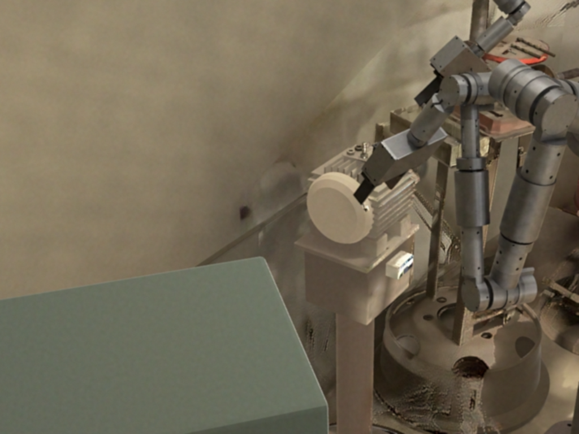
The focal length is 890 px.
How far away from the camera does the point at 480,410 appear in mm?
2861

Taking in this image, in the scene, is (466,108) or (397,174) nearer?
(466,108)

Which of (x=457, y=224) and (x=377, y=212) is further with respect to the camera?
(x=377, y=212)

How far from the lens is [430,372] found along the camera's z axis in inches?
112.19

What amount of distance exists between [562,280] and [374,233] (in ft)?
6.274

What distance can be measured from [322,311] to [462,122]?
1723 millimetres

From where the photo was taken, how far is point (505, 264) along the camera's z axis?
5.052 feet

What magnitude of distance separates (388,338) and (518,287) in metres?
1.447

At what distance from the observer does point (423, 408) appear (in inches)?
114.92

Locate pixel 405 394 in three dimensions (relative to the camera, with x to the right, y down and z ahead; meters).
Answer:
(0.383, 0.589, 2.959)

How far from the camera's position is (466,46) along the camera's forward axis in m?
2.019

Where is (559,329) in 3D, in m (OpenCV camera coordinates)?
(0.985, 0.411, 3.260)

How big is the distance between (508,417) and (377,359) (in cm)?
50.1

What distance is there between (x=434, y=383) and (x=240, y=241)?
2.686ft

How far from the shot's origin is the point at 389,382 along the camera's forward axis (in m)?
3.025

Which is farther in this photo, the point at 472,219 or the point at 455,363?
the point at 455,363

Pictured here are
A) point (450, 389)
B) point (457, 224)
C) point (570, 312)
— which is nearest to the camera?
point (457, 224)

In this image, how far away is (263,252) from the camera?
2.696 meters

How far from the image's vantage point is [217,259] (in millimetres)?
2511

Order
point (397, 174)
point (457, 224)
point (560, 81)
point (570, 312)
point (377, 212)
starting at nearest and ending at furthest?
1. point (560, 81)
2. point (457, 224)
3. point (397, 174)
4. point (377, 212)
5. point (570, 312)

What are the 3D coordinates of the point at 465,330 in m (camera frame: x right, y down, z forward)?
(0.563, 0.364, 2.855)

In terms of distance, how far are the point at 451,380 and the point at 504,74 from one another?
157.4cm

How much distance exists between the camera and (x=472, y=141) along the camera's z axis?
59.99 inches
